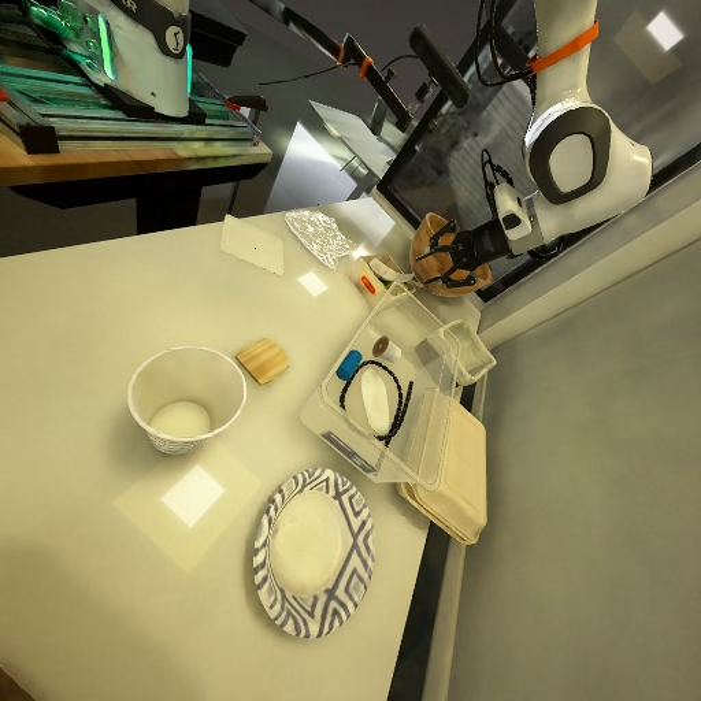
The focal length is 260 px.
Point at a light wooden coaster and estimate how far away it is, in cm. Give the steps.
Pixel: (269, 358)
Edge pixels: (249, 343), (277, 375)
Size in pixels = sqrt((277 - 249)^2 + (375 - 343)^2) = 43 px
Actual size ≈ 6.6 cm
Distance = focal length * actual size / size in pixels = 260 * 6.6 / 43 = 39.9 cm
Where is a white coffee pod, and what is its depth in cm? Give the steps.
Pixel: (388, 349)
Edge pixels: (376, 342), (395, 361)
Size in pixels = sqrt((395 - 376)^2 + (361 - 342)^2) = 27 px
Actual size ≈ 5.7 cm
Distance = focal length * actual size / size in pixels = 260 * 5.7 / 27 = 54.9 cm
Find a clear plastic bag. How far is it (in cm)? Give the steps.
Pixel: (321, 243)
Edge pixels: (297, 210), (342, 255)
Size in pixels = sqrt((342 - 297)^2 + (255 - 210)^2) = 64 px
Actual size ≈ 16.1 cm
Distance = focal length * actual size / size in pixels = 260 * 16.1 / 64 = 65.4 cm
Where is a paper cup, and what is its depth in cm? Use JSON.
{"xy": [195, 411], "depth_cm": 31.6}
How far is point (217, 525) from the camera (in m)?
0.280
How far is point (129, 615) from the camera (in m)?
0.220
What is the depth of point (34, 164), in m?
0.365
